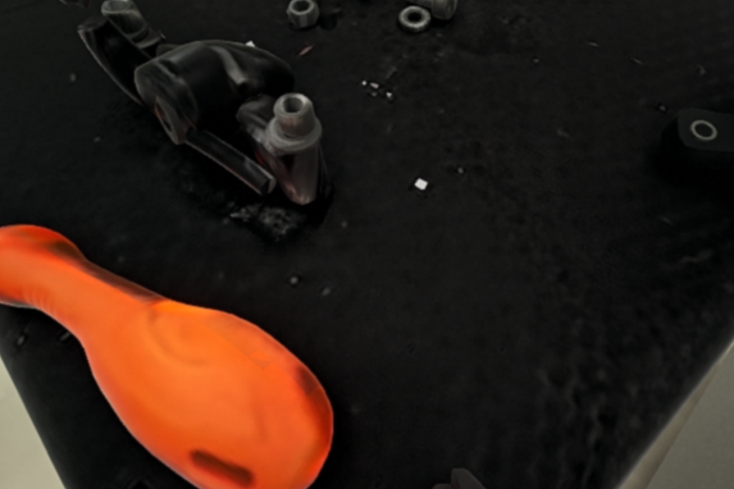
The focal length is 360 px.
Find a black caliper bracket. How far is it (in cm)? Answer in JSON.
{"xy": [199, 74], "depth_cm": 9.4}
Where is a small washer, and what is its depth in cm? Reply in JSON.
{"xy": [404, 18], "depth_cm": 14.4}
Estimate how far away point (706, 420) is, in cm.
42.6
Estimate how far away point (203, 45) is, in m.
0.10
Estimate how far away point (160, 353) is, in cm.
7.5
